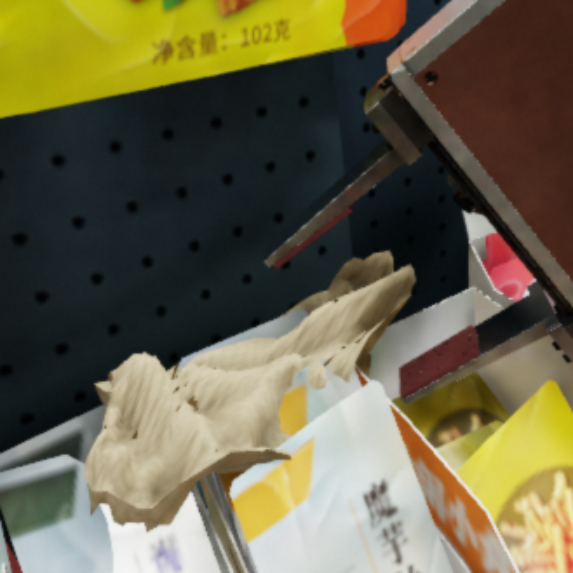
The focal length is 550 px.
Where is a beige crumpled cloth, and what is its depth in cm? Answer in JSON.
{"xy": [188, 436], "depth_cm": 18.7}
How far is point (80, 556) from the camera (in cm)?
20.2
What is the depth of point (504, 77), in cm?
17.8
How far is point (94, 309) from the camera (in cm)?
26.6
